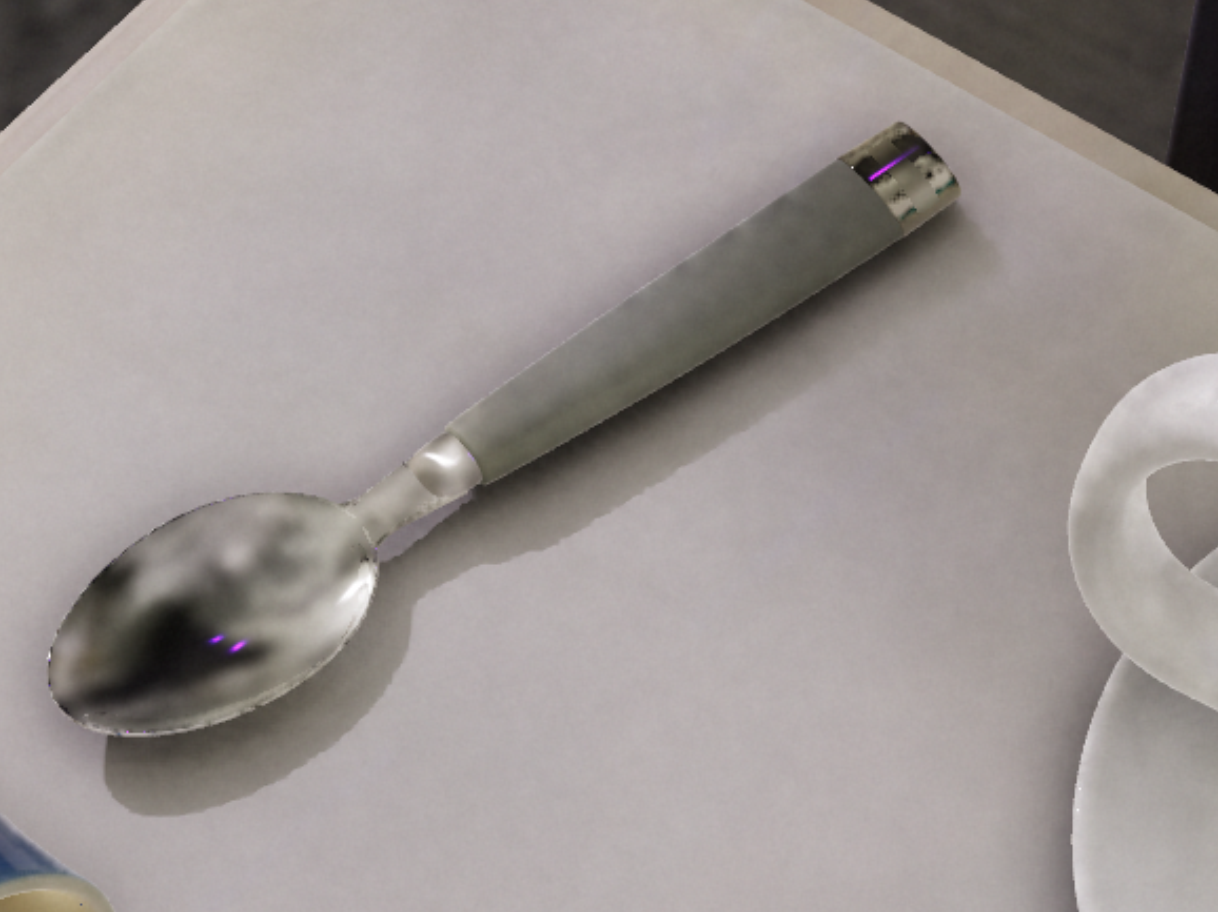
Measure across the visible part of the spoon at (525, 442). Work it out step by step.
Physical span ≈ 15.3 cm
Edge pixels: (55, 701), (916, 228)
Apparent span = √((916 - 55)² + (701 - 228)²) = 982 px
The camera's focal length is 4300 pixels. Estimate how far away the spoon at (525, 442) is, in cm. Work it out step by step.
Distance from the camera = focal length × physical span / apparent span = 4300 × 15.3 / 982 = 67.0 cm
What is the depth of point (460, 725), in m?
0.622
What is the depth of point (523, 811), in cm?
61.4
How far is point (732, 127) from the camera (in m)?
0.688
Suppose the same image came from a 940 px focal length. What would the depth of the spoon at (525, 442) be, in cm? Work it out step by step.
Distance from the camera = focal length × physical span / apparent span = 940 × 15.3 / 982 = 14.6 cm
